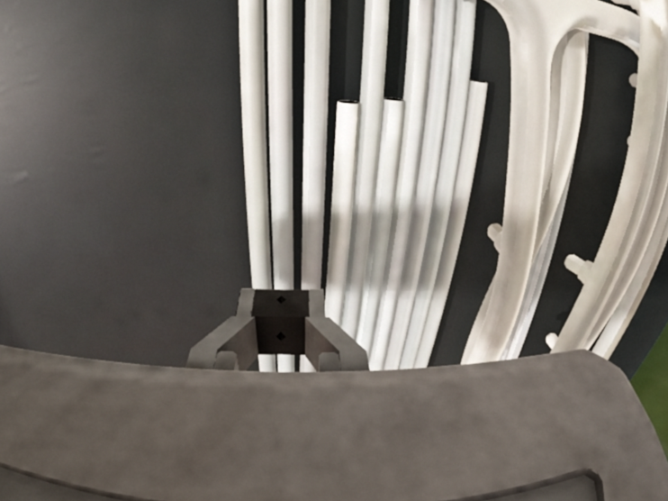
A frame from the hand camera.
For the tool tip to get to the white pole at pixel (256,41), move it 11 mm left, 88 mm up and 46 mm forward.
Point (595,17) lies ahead of the gripper tips, along the gripper axis, by 18 mm.
Straight-line range from the fingertips to point (523,8): 136 mm.
The lateral and vertical move bringing the gripper in line with point (595,17) is 118 mm right and 111 mm up.
In the wrist camera image, pointing straight at point (470,27) requires the gripper to move up.
The lateral shift required before the jaws line up with point (470,27) is 78 mm right.
